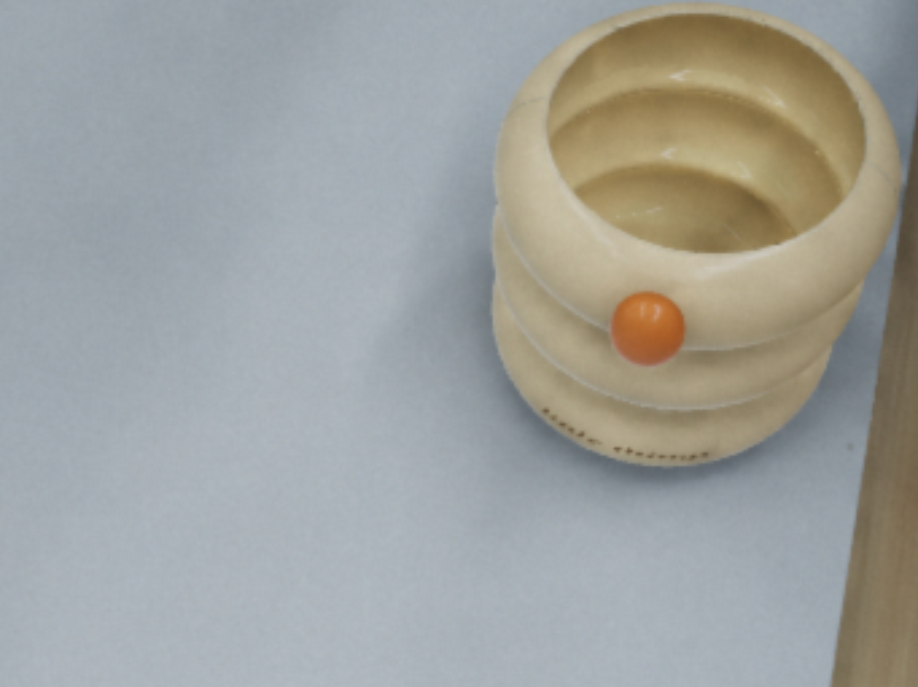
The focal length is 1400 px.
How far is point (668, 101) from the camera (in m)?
0.421
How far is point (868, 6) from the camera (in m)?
0.503
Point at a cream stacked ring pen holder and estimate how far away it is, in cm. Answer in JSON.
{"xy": [725, 152], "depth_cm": 42.7}
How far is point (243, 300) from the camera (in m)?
0.450
